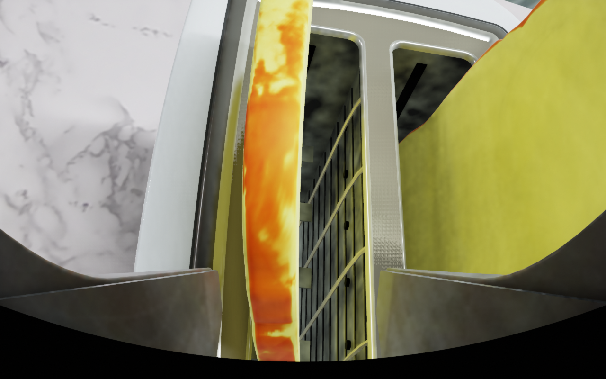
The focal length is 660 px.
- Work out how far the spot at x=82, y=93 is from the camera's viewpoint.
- 39.7 cm
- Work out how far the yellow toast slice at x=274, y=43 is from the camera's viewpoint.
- 12.9 cm
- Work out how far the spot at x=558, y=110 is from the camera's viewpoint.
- 16.6 cm
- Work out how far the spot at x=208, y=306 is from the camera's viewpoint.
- 11.1 cm
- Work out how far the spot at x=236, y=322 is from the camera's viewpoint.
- 16.7 cm
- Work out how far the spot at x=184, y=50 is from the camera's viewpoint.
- 21.0 cm
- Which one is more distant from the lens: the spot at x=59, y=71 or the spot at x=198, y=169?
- the spot at x=59, y=71
